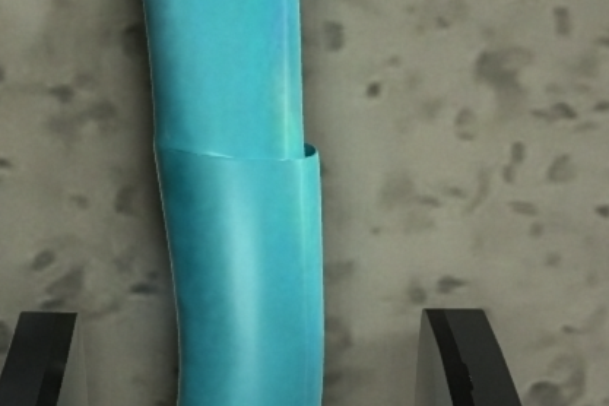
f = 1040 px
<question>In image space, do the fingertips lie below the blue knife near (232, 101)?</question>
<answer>yes</answer>
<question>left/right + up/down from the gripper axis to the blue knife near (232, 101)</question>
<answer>left 0.3 centimeters and up 3.2 centimeters</answer>
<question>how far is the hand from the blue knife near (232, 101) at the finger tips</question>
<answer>approximately 3.5 centimeters</answer>
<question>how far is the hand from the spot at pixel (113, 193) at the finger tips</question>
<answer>approximately 3.4 centimeters</answer>
